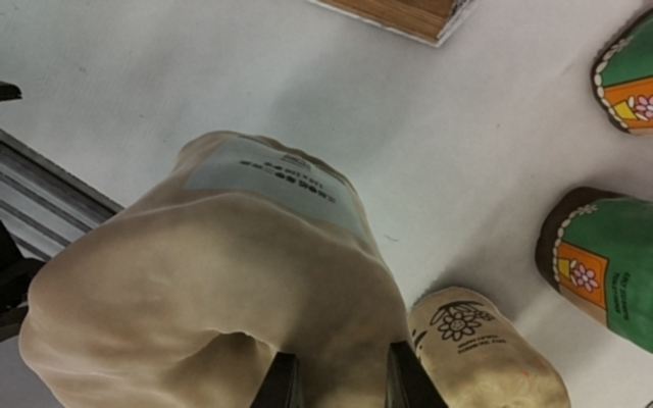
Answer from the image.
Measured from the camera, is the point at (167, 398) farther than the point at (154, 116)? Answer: No.
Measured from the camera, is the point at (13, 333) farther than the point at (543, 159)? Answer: No.
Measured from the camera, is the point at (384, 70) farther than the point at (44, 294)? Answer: Yes.
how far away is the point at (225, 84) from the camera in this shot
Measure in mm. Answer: 310
